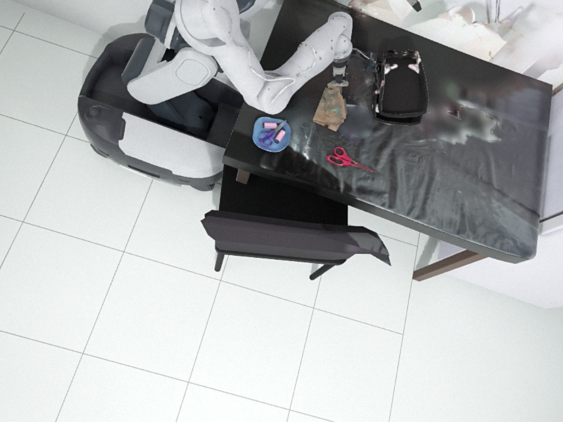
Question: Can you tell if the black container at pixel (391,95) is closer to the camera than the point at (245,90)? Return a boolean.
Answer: False

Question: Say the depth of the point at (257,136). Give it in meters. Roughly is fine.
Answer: 1.5 meters

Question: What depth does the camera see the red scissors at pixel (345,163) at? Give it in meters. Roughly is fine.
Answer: 1.6 meters

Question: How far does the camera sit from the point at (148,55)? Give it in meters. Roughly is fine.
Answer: 1.8 meters

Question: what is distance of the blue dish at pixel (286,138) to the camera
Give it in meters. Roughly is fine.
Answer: 1.5 meters

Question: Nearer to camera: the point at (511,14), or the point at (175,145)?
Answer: The point at (511,14)

